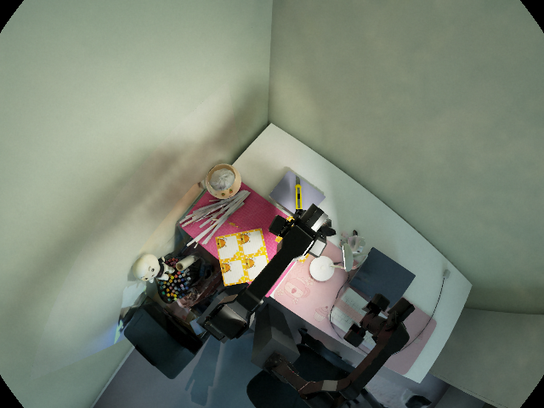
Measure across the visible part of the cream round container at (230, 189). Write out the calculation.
Physical span ≈ 13.4 cm
Edges: (205, 181), (241, 181)
Span in pixels = 241 − 205 = 36 px
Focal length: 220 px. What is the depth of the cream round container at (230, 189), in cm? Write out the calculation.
Depth = focal length × physical span / span in pixels = 220 × 13.4 / 36 = 81.9 cm
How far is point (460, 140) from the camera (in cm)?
41.6
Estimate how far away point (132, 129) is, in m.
0.385
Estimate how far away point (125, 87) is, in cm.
30.3
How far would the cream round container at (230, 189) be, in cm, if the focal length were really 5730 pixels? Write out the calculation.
Depth = focal length × physical span / span in pixels = 5730 × 13.4 / 36 = 2132.8 cm
